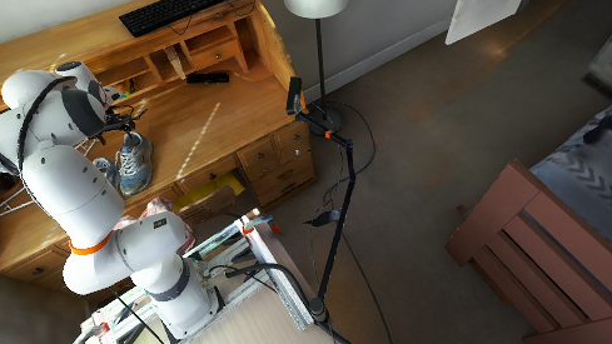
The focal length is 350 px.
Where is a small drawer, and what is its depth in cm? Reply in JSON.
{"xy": [215, 54], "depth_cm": 148.6}
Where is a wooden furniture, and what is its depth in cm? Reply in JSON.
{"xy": [270, 180], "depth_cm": 180.1}
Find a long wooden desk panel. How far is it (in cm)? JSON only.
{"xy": [139, 48], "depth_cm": 125.4}
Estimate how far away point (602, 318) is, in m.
1.137
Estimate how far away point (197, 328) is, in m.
0.997
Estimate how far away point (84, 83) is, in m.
1.026
